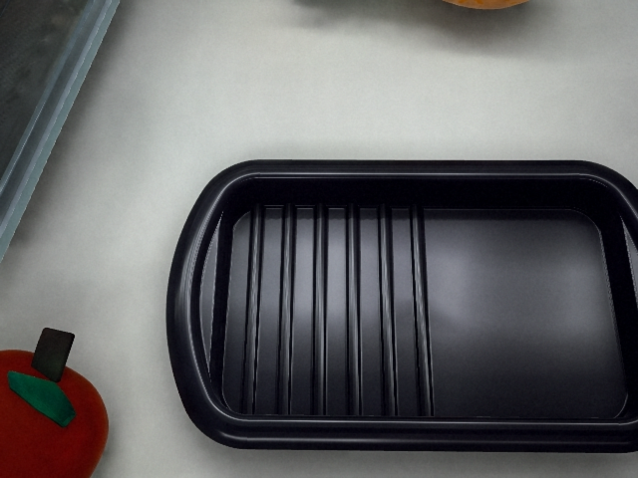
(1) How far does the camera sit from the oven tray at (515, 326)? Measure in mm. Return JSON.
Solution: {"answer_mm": 384}
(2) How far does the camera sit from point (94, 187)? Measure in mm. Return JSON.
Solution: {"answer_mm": 424}
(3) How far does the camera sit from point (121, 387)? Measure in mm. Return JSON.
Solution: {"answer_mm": 377}
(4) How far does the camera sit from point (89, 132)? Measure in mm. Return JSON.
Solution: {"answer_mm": 439}
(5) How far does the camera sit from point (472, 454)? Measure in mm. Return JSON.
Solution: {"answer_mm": 361}
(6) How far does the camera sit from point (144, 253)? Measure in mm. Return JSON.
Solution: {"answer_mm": 407}
